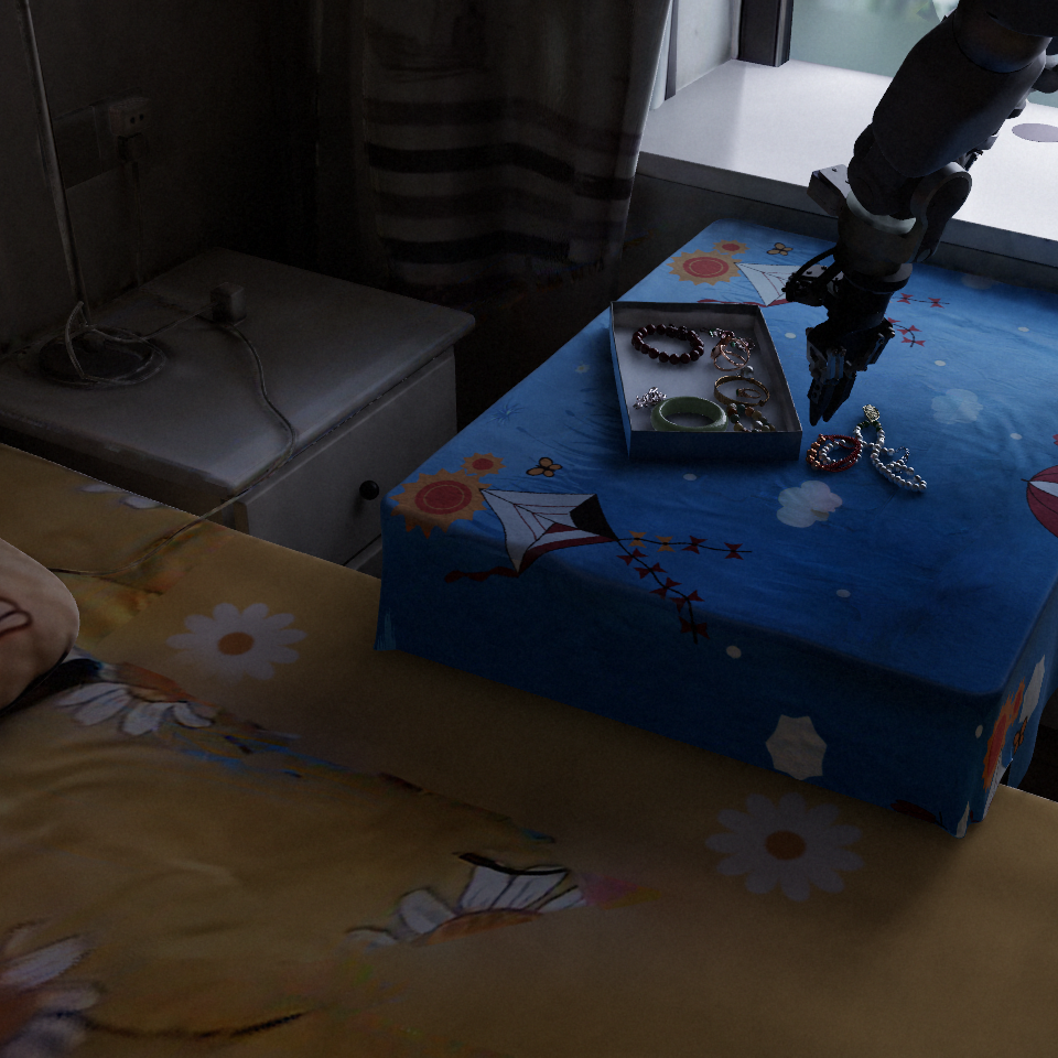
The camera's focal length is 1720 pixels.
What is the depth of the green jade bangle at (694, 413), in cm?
178.9
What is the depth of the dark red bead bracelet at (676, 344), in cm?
197.6
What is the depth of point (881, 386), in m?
1.92
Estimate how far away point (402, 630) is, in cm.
171.0
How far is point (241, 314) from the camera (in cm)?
227.9
